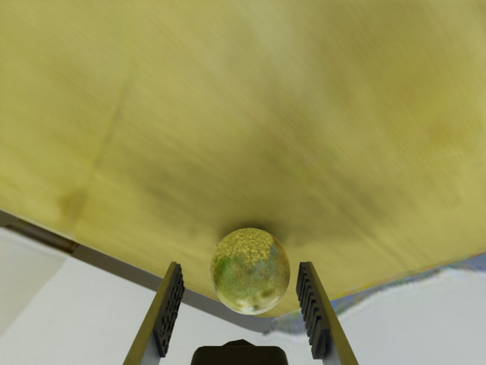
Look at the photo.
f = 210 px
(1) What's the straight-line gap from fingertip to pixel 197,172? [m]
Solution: Around 0.069 meters, I'd say.
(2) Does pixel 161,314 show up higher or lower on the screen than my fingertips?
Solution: Pixel 161,314 is lower in the picture.
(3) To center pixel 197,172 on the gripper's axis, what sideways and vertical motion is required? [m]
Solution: You'd move 0.026 meters to the left and 0.061 meters up.
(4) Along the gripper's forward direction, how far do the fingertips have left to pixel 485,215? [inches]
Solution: Something like 0.4 inches.
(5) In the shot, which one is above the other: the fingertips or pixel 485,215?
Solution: In the shot, pixel 485,215 is above the fingertips.
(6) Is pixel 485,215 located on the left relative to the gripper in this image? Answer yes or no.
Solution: No
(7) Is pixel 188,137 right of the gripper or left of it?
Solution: The answer is left.
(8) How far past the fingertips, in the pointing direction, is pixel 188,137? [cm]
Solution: Estimated 1.5 centimeters.
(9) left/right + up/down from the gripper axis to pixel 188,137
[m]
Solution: In the end effector's frame, pointing the fingers straight at pixel 188,137 calls for a shift of 0.027 meters to the left and 0.083 meters up.
